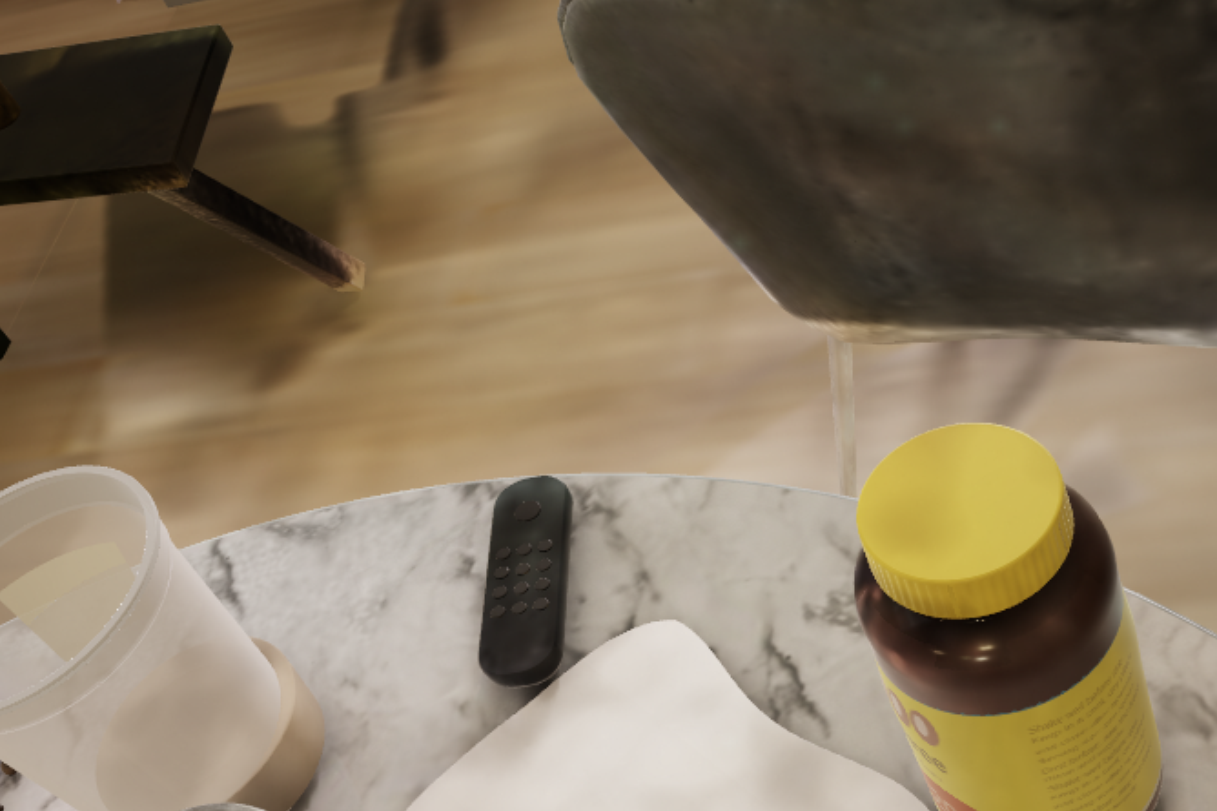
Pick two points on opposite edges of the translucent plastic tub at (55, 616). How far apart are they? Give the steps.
Actual size ≈ 10.3 cm
Opposite edges: (44, 788), (179, 552)
Apparent size = √((179 - 44)² + (788 - 552)²) = 272 px
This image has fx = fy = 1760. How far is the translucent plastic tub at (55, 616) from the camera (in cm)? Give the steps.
Depth = focal length × actual size / apparent size = 1760 × 10.3 / 272 = 66.6 cm
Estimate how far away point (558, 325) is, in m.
2.03
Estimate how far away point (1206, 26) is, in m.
0.89
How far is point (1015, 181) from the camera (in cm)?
100.5
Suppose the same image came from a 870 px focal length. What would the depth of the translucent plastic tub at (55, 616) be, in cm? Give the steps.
Depth = focal length × actual size / apparent size = 870 × 10.3 / 272 = 32.9 cm
